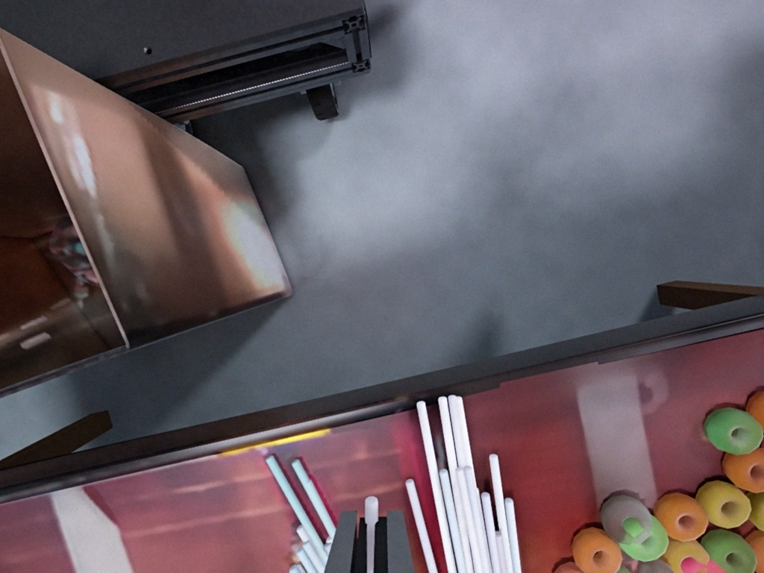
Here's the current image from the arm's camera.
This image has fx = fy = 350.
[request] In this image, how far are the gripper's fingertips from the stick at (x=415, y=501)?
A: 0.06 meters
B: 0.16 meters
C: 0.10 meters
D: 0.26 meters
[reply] A
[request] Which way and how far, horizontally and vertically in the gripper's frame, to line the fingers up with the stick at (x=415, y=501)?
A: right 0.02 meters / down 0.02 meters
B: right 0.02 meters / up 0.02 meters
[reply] A
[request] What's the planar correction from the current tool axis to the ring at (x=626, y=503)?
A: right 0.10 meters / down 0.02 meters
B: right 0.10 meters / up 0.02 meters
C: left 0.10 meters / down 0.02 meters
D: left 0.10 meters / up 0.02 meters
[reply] A
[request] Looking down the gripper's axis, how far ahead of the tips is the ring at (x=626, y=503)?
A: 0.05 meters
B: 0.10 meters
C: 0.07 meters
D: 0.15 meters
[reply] A
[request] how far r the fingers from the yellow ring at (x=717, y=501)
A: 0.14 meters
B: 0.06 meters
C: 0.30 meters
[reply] A
